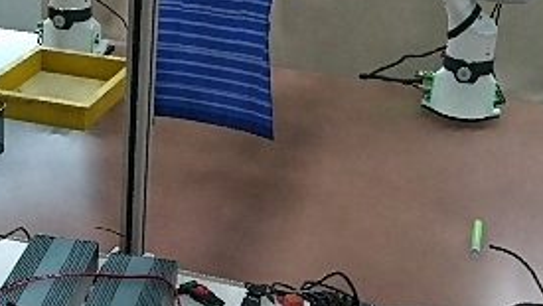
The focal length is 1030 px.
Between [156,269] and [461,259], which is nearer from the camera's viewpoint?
[156,269]

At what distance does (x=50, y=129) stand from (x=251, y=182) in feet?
1.674

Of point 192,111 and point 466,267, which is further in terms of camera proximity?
point 192,111

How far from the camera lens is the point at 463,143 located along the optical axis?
2.463 metres

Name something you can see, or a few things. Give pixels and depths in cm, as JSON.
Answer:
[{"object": "power supply", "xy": [111, 305], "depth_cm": 157.2}, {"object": "tub", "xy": [42, 76], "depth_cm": 264.6}]

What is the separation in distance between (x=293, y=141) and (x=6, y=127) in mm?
661

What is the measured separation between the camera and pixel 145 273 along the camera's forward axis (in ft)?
5.478

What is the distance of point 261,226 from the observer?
6.497 ft

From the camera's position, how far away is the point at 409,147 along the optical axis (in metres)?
2.413

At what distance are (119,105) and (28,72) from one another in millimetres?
287

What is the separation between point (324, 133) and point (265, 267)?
676mm

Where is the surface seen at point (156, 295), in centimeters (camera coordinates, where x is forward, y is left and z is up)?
(161.2, 18.0, -22.3)

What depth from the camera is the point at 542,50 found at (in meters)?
3.422

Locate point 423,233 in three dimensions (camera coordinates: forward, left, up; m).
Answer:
(2.013, -0.286, -0.153)

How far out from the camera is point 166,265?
1.705 meters

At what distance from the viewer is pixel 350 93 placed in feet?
8.923

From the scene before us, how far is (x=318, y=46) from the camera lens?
356.5 cm

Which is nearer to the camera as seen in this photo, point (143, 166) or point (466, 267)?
point (143, 166)
